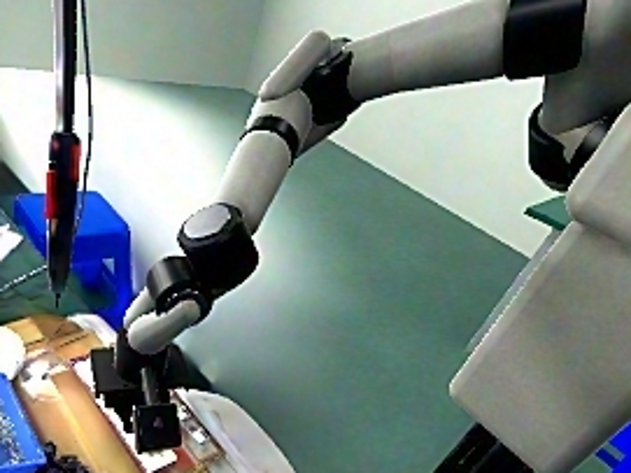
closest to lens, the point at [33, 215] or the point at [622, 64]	the point at [622, 64]
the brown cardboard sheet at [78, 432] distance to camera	55 cm
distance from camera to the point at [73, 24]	60 cm
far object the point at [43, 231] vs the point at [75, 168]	the point at [43, 231]
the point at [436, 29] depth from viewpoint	58 cm
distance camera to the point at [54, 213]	64 cm
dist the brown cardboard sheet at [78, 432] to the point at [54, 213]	31 cm
